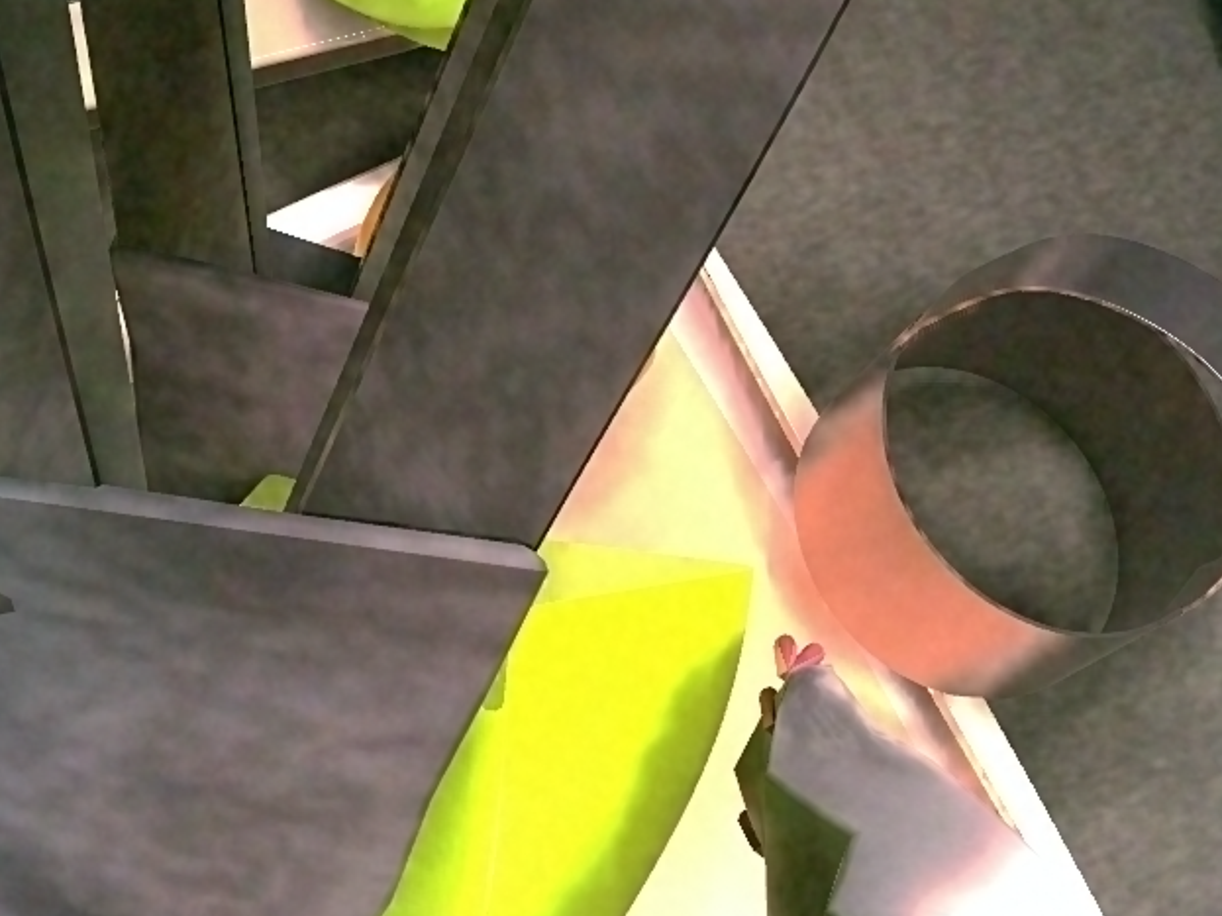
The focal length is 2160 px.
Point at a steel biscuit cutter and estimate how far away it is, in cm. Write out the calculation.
Position in the image: (1130, 412)
Edge pixels: (910, 323), (1187, 611)
Apparent span = √((1187 - 910)² + (611 - 323)²) = 400 px
Real span ≈ 6.0 cm
Distance from the camera = focal length · real span / apparent span = 2160 · 6.0 / 400 = 32.4 cm
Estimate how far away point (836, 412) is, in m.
0.337
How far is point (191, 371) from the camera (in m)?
0.144
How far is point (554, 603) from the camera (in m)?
0.116
